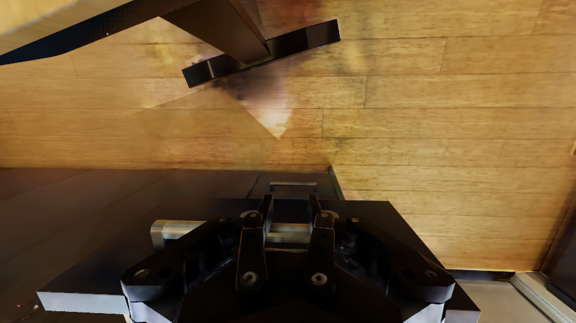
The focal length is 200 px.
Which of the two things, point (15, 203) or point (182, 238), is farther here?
point (15, 203)

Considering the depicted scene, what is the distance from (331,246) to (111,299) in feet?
0.553

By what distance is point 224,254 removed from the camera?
4.84 inches

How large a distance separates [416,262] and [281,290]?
6.0 centimetres

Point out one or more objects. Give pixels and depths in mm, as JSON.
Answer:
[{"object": "drawer", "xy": [284, 184], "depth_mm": 726}]

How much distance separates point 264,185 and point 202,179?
271mm

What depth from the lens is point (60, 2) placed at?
8.37 inches

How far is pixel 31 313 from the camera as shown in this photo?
30.1 cm

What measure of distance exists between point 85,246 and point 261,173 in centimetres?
60.1

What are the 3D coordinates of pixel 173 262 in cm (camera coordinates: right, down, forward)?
(-5.0, 4.5, 8.8)

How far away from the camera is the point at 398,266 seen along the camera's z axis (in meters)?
0.083

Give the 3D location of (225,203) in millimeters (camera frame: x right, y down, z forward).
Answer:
(-83, 58, 272)

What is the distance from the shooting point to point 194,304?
0.233 feet

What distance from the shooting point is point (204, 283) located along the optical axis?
0.081 m

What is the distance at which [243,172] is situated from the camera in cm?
93.0

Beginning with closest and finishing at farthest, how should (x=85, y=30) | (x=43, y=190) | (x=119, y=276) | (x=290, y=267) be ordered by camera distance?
1. (x=290, y=267)
2. (x=119, y=276)
3. (x=85, y=30)
4. (x=43, y=190)

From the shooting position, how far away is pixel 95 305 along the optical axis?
5.85 inches

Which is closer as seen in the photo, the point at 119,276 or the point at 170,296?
the point at 170,296
